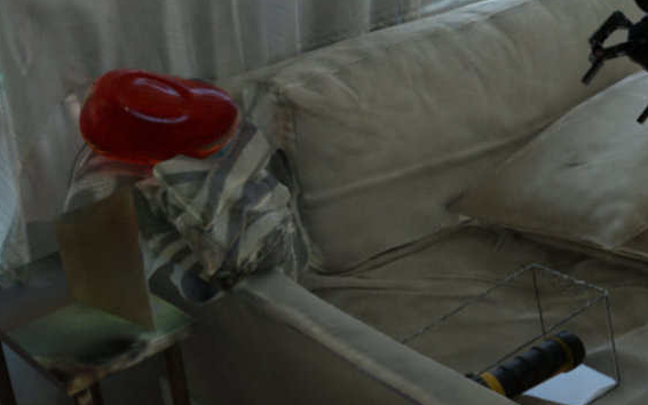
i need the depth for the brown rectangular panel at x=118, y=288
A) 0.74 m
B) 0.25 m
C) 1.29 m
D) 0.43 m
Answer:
C
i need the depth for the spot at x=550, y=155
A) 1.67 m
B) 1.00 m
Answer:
A
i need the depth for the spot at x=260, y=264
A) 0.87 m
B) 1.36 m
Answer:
B
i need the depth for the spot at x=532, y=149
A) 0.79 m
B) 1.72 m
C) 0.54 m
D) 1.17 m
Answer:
B
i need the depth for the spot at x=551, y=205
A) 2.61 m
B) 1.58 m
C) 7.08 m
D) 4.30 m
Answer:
B
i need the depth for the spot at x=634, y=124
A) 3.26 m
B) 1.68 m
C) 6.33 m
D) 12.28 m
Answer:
B
